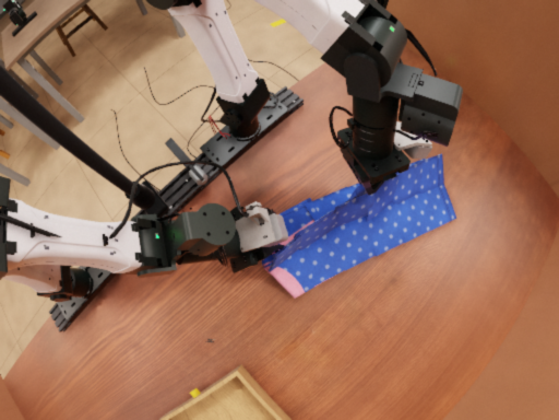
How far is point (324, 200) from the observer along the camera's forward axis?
0.561m

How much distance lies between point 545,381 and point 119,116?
215.5 centimetres

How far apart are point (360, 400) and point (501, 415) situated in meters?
0.285

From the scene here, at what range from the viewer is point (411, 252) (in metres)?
0.530

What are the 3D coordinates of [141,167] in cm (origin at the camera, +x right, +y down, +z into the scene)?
(-76.7, -23.3, 143.2)

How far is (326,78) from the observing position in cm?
65.3

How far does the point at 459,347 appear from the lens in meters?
0.467

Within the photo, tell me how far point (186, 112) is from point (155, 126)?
201 millimetres

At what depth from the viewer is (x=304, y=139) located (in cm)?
60.6

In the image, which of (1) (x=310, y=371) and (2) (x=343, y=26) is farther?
(1) (x=310, y=371)

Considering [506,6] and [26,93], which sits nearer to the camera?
[26,93]

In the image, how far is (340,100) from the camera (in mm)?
633

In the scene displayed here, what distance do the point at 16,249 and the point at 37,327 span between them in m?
1.760

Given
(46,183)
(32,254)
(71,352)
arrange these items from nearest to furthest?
(32,254)
(71,352)
(46,183)

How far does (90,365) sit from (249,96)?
67.1 cm

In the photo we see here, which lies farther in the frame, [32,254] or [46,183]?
[46,183]

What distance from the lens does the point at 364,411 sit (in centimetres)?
44.5

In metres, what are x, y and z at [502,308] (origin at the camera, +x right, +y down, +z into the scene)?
(0.513, 0.227, 0.480)

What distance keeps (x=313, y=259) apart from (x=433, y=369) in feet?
1.156

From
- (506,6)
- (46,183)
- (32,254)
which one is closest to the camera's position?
(32,254)

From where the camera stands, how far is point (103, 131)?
1.522 m

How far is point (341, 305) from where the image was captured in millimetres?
509

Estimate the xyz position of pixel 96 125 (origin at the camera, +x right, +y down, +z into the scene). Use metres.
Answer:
(-1.209, -0.559, 1.542)
